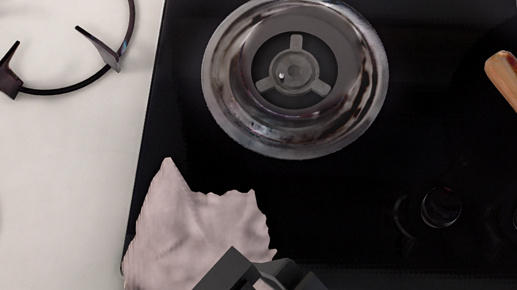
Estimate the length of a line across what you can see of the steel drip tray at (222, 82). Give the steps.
Real size ≈ 21.5 cm
Opposite edges: (201, 75), (388, 75)
Size in the image = 388 - 201 = 187 px
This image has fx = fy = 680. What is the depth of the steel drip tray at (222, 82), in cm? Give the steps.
Distance from the camera = focal length × real size / size in the image = 680 × 21.5 / 187 = 78.2 cm
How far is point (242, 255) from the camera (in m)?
0.49
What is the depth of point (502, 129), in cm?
75.1
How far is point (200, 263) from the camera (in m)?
0.69
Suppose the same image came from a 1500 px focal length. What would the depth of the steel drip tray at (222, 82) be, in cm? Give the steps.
Distance from the camera = focal length × real size / size in the image = 1500 × 21.5 / 187 = 172.5 cm
